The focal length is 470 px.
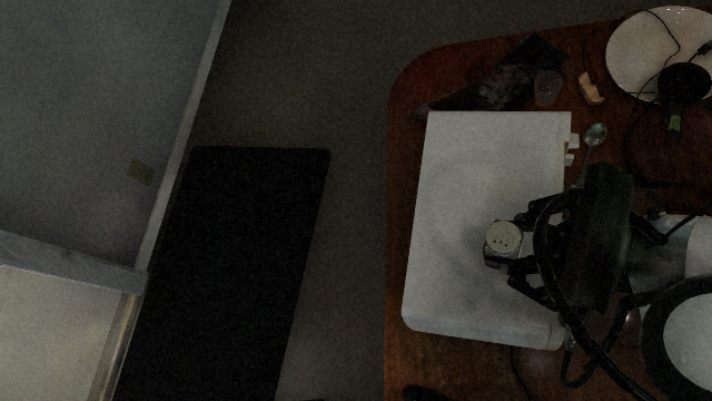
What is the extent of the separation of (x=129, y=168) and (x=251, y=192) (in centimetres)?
49.7

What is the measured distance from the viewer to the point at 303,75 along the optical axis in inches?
85.79

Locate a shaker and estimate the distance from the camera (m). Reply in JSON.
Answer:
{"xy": [487, 252], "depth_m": 0.587}

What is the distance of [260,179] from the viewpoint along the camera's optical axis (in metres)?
2.037

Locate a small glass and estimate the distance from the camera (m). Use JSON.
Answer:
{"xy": [552, 85], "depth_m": 0.953}

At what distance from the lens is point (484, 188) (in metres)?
0.737

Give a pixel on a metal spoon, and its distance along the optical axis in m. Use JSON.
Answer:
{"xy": [596, 131], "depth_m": 0.904}

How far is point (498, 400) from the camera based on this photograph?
81.3 cm

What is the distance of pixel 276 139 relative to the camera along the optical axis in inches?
82.62

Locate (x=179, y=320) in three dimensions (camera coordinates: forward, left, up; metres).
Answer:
(1.918, 0.716, -0.486)

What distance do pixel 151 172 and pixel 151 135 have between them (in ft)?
0.518

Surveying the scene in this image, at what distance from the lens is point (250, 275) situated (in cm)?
189.6

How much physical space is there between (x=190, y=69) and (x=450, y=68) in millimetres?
1568

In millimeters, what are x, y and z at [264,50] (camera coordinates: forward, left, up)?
(2298, 447, 728)

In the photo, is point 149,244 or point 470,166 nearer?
point 470,166

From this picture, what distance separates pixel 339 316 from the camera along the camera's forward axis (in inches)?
68.81

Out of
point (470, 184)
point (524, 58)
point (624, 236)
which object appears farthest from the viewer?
point (524, 58)

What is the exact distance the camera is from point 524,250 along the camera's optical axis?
27.12 inches

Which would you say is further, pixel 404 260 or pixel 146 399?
pixel 146 399

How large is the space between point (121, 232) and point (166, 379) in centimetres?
61.2
